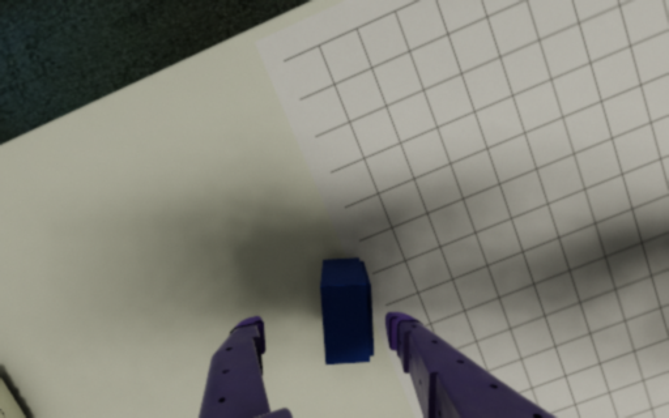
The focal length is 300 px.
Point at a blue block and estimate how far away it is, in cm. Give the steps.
Location: (354, 289)
Edge pixels: (343, 258), (350, 362)
Span in pixels = sqrt((350 - 343)**2 + (362 - 258)**2) = 104 px
Physical span ~ 4.2 cm
Distance = focal length * physical span / span in pixels = 300 * 4.2 / 104 = 12.1 cm
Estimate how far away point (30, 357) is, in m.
0.150
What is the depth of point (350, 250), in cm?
14.2
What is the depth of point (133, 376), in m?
0.152
